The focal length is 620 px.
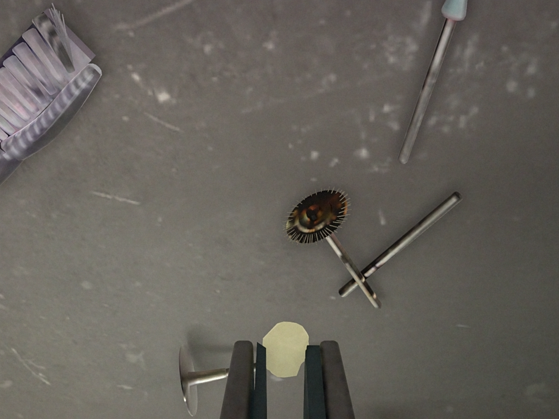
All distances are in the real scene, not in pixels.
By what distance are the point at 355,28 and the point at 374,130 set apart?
0.084 feet

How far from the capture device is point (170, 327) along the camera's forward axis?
0.20 meters

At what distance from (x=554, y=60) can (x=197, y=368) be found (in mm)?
141

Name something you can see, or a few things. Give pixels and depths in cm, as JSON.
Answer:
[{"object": "small beige slab", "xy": [281, 363], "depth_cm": 13.0}, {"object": "light blue bur", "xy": [454, 13], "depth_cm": 12.6}, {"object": "bare mandrel", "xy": [445, 207], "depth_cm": 15.6}, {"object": "purple toothbrush", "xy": [56, 67], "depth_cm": 13.7}, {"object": "wire wheel brush bur", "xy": [312, 220], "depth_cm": 15.3}, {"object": "silver disc", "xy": [189, 391], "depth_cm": 19.0}]

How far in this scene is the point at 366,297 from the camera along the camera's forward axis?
0.595 feet

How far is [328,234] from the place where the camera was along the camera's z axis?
0.487ft

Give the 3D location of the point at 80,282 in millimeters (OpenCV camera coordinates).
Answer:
(-61, 22, 190)

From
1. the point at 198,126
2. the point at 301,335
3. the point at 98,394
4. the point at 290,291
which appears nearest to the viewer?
the point at 301,335

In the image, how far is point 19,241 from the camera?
0.18 m

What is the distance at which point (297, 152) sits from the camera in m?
0.16

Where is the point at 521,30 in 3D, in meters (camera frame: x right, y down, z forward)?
(0.051, -0.038, 0.133)

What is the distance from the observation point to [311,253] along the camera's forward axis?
174 millimetres

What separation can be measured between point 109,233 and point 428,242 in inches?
3.50

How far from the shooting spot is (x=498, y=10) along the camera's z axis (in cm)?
13.1

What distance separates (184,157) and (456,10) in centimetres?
7.4

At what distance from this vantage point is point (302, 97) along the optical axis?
0.482ft

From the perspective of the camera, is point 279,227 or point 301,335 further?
point 279,227
